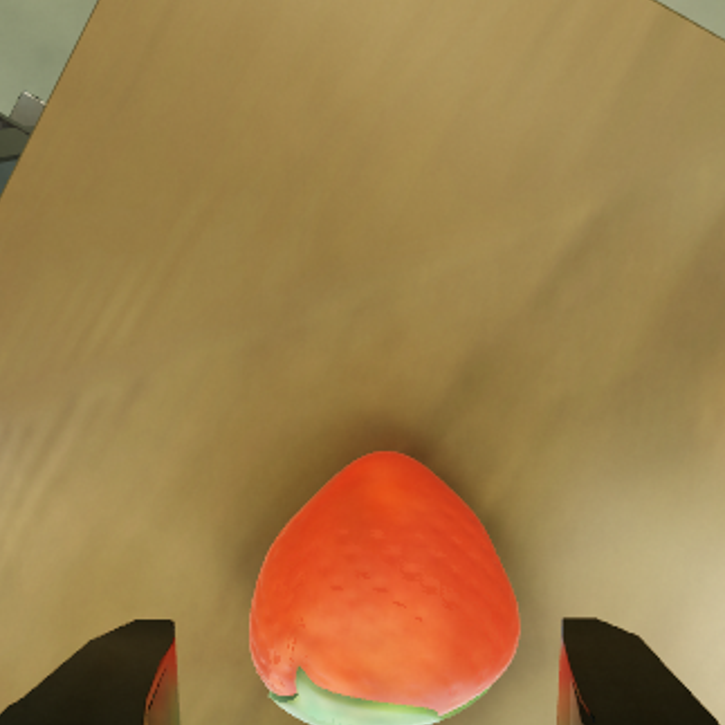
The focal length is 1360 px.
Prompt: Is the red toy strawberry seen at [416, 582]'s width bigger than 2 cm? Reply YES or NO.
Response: YES

